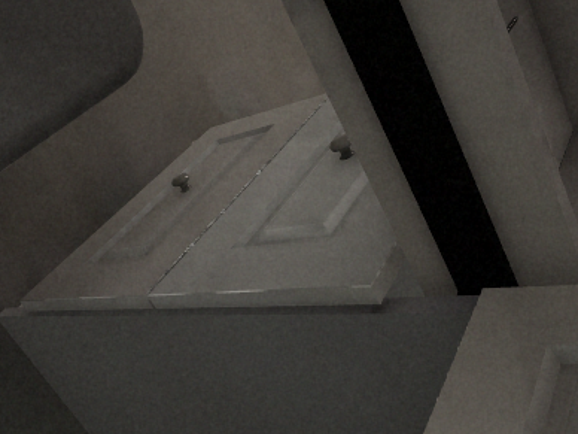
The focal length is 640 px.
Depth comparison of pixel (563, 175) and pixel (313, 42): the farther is pixel (563, 175).
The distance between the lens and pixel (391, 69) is 32 centimeters.
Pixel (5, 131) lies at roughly 49 centimeters from the camera.
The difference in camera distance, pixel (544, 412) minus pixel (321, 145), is -39 centimeters.
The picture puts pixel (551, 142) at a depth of 61 centimeters.
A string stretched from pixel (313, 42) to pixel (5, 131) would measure 28 centimeters.
